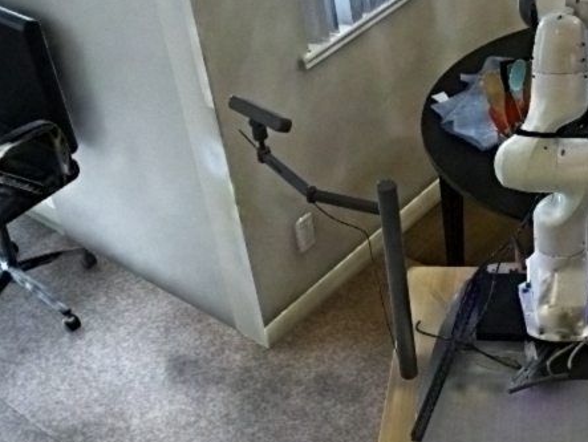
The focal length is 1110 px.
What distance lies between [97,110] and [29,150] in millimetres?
324

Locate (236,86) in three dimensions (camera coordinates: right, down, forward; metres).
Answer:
(-0.155, -0.364, 3.001)

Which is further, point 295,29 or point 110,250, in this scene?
point 110,250

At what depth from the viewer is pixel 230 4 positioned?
113.26 inches

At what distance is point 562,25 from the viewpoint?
2061 mm

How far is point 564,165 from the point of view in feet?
6.985

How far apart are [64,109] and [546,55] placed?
5.964 feet

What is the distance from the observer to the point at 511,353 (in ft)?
7.604

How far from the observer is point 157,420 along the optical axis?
3.347m

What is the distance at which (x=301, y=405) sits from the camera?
3.303m

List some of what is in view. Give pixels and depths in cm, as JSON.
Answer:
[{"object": "office chair", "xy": [33, 116], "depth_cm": 353.5}]

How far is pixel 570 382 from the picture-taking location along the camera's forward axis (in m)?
2.231

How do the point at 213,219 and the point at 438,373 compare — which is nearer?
the point at 438,373

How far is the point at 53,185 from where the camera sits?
3.496 m

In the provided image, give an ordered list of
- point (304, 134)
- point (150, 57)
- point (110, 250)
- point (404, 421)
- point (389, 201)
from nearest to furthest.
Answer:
1. point (389, 201)
2. point (404, 421)
3. point (150, 57)
4. point (304, 134)
5. point (110, 250)

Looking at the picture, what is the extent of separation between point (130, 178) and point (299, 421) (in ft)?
3.066

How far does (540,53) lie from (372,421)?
145.7 centimetres

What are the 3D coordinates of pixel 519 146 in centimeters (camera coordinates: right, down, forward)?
(44.3, -14.6, 215.6)
